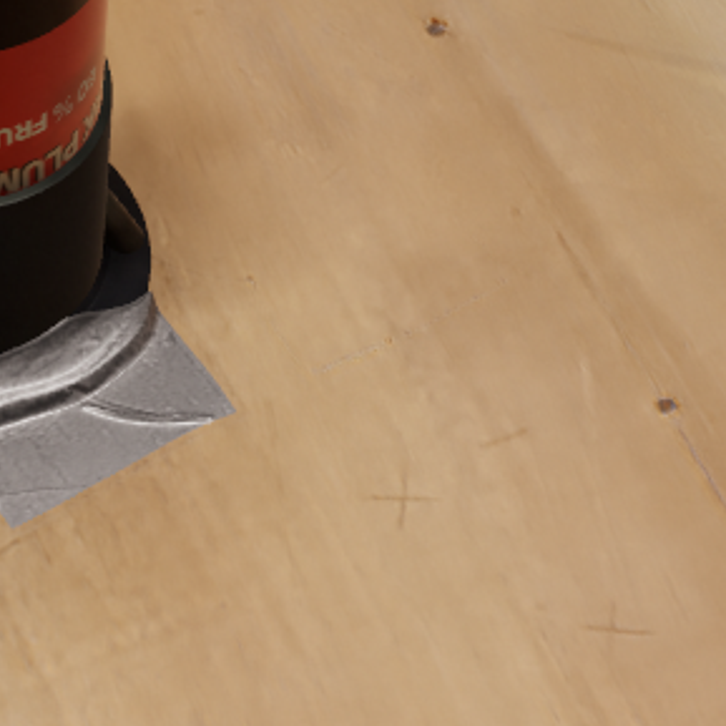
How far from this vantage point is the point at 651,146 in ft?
1.394

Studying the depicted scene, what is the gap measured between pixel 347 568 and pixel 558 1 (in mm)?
235

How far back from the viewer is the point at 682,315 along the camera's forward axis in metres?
0.390

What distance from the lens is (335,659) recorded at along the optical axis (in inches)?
12.04

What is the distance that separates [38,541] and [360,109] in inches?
7.04

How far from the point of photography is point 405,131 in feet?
1.321

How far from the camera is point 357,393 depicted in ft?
1.142

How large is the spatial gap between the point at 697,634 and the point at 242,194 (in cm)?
18.4

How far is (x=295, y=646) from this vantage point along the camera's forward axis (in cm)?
30.5

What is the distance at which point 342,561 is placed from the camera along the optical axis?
1.051ft

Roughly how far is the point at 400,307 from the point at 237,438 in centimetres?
6.8

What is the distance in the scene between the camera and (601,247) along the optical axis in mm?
397

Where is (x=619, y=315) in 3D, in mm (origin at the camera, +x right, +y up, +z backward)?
(79, 14, -385)

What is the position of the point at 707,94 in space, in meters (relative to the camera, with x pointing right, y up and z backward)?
(0.120, 0.093, -0.444)
